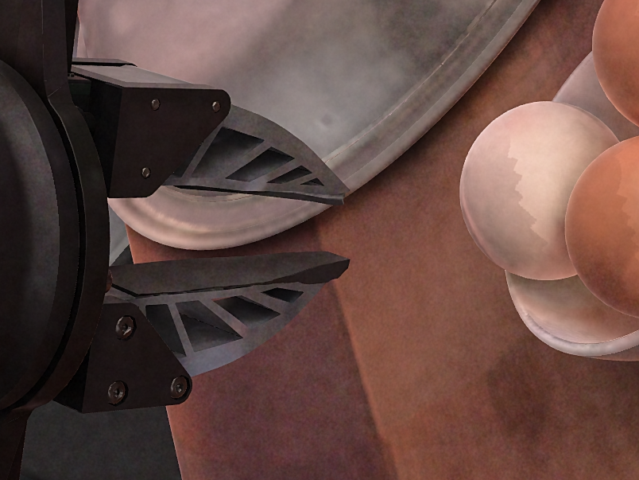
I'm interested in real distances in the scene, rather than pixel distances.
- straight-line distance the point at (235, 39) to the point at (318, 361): 11.8 cm
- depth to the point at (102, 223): 51.7 cm
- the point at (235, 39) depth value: 85.8 cm
